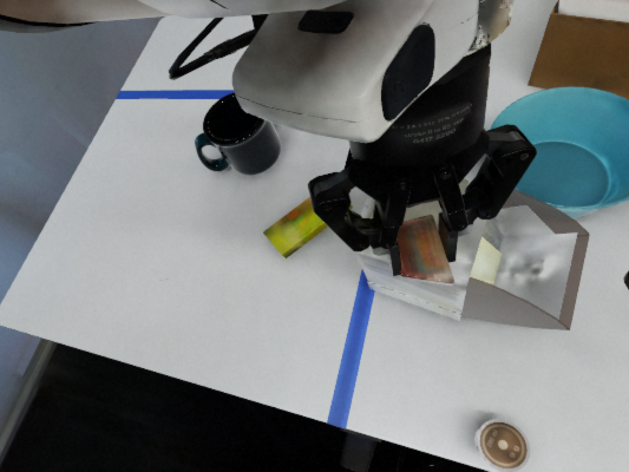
Q1. Judging from the image, how far is pixel (163, 145) from the dark mug located at (256, 146) in inches? No need to be exact. Just the number.
A1. 10

Q2. Judging from the image, how far is the yellow block located at (300, 218) from the small brown block located at (420, 266) in inches? No need to be exact. Just the number.
A2. 12

Q3. Judging from the image, how far is pixel (388, 281) from the small white cup located at (490, 438) in inches? No need to be exact. Just the number.
A3. 7

Q4. Judging from the image, how far is pixel (233, 287) from pixel (529, 189) in inches? No need to be exact. Just the number.
A4. 17

